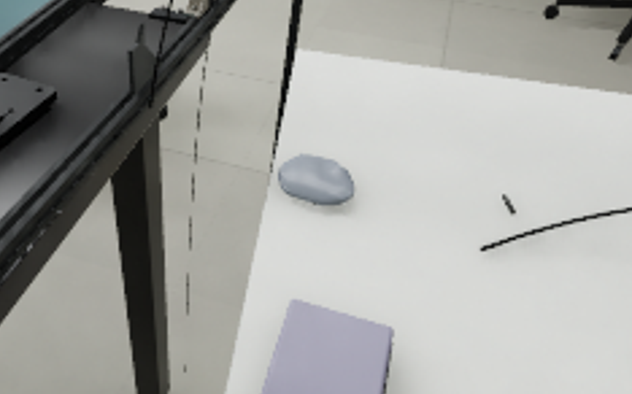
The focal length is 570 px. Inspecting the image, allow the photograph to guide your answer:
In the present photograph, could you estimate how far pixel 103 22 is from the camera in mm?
647

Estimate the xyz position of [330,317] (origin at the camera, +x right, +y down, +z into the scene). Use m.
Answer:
(0.007, 0.075, 0.358)

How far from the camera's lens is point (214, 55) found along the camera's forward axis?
216.8 cm

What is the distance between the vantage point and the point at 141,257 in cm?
78.1

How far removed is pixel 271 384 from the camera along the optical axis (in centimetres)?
31.3

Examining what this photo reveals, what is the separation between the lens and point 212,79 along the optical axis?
2031mm

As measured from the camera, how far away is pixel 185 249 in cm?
138.7

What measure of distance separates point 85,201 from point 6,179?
64 millimetres

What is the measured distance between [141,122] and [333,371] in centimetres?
31.6

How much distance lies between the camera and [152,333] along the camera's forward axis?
2.924 ft

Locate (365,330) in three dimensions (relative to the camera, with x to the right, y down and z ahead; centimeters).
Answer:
(2.8, 8.1, 35.5)

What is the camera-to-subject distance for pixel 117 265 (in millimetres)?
1310

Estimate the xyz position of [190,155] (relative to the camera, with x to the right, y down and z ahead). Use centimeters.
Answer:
(-37.9, -12.4, 168.3)

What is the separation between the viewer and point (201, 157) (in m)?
1.680
